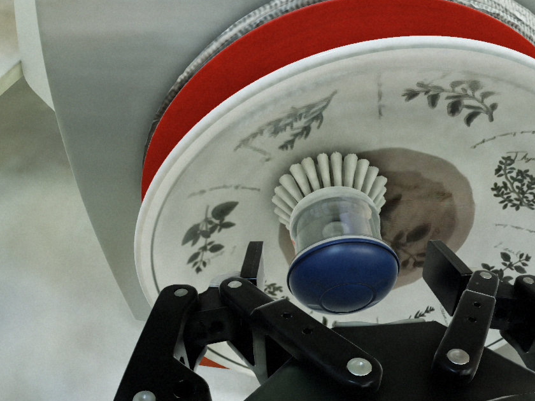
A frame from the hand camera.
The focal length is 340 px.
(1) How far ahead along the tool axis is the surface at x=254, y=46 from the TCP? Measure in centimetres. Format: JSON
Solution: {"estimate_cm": 2.3}
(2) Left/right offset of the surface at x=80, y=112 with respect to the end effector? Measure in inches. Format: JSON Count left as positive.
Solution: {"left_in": 6.8}
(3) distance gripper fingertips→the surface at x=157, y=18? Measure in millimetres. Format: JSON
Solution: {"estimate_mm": 165}
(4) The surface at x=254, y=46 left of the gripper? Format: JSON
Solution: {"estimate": true}
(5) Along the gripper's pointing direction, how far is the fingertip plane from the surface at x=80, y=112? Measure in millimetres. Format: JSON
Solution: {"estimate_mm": 54}
